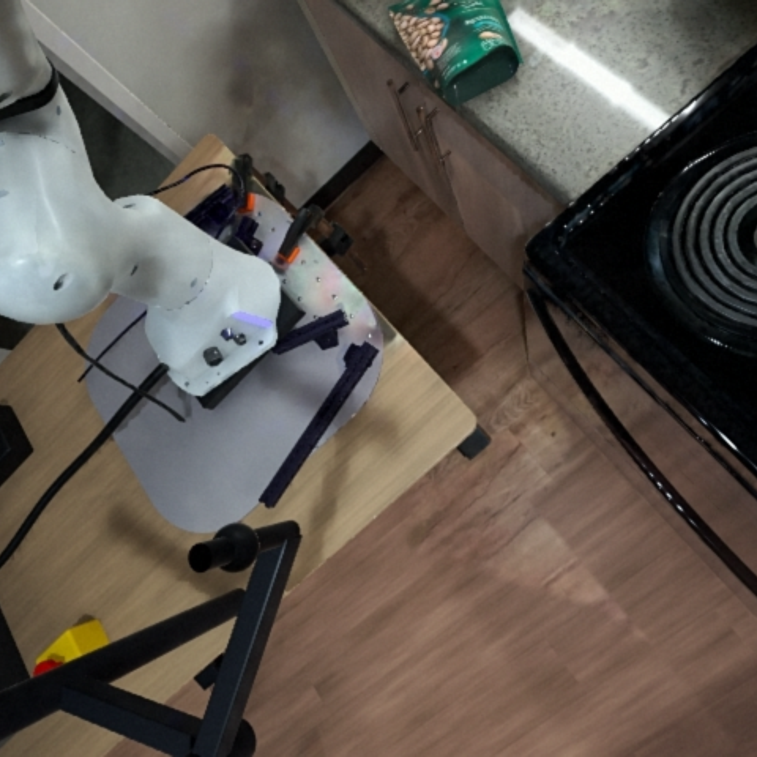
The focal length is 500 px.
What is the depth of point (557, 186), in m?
0.62
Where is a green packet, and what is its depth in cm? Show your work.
Position in the image: (478, 54)
Edge pixels: (414, 60), (505, 15)
Apparent size = √((505 - 414)² + (60 - 15)²) = 102 px
Real size ≈ 13.2 cm
Distance from the camera = focal length · real size / apparent size = 500 · 13.2 / 102 = 64.7 cm
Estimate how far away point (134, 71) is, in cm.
102.3
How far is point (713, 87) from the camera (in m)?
0.51
